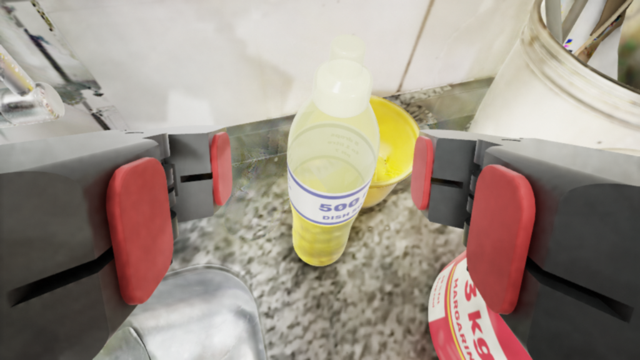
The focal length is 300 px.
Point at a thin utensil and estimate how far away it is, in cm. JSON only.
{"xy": [619, 10], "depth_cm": 30.0}
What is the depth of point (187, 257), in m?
0.311
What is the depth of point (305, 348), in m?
0.273
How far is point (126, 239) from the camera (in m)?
0.064
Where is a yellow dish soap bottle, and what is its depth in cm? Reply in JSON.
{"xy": [335, 154], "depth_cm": 15.2}
